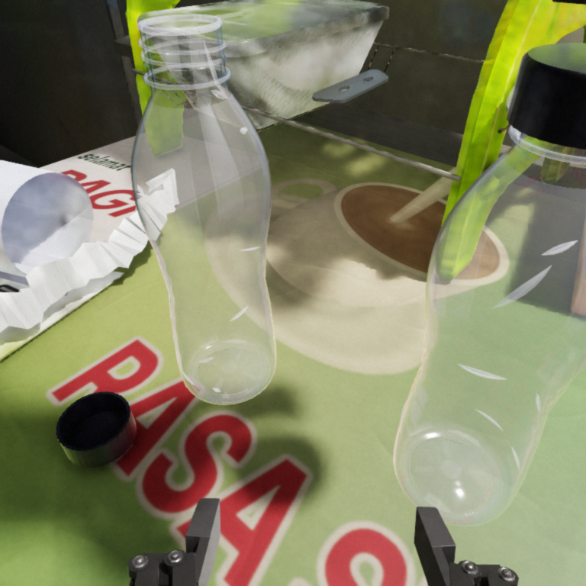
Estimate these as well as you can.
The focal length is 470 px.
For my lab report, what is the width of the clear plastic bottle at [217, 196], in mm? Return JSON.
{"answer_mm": 62}
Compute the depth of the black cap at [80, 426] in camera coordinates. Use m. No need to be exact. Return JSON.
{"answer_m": 0.28}
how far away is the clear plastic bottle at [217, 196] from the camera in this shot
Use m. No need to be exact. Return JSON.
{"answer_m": 0.20}
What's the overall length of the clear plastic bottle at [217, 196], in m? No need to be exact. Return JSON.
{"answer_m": 0.20}
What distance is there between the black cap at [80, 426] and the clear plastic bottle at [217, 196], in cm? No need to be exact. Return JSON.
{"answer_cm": 17}
